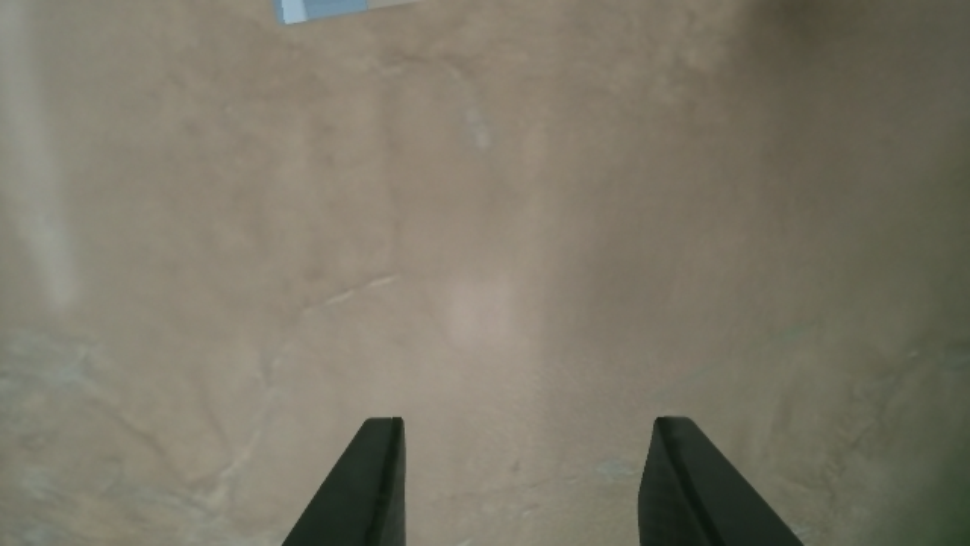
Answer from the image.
- Give me the range from the camera to the spot at (70, 519).
- Estimated at 23.5 cm.
- How far from the tips of my gripper is the spot at (302, 325)?
- The spot at (302, 325) is 11.5 cm away.
- How far in front of the end effector tip, along its axis, is the spot at (449, 385)?
- About 9.3 cm.
- how far is the spot at (70, 519) off the gripper centerline, left or right?
- About 10.1 cm left, I think.
